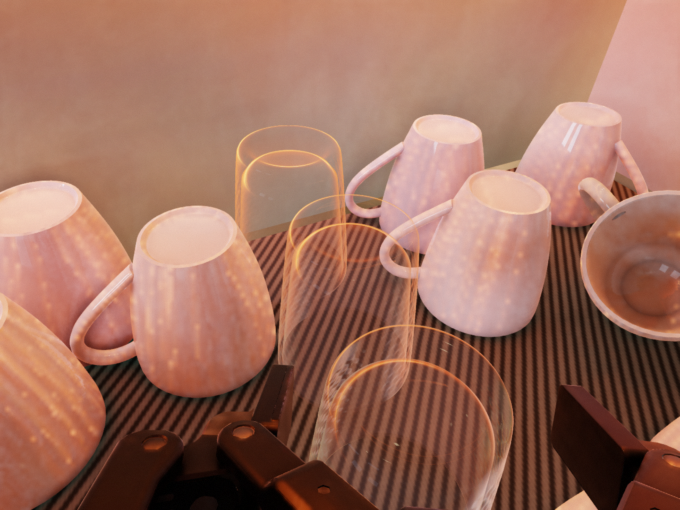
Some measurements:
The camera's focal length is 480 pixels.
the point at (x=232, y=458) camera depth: 10.1 centimetres
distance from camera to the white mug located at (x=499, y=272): 26.9 centimetres
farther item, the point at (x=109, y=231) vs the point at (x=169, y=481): The point at (x=109, y=231)
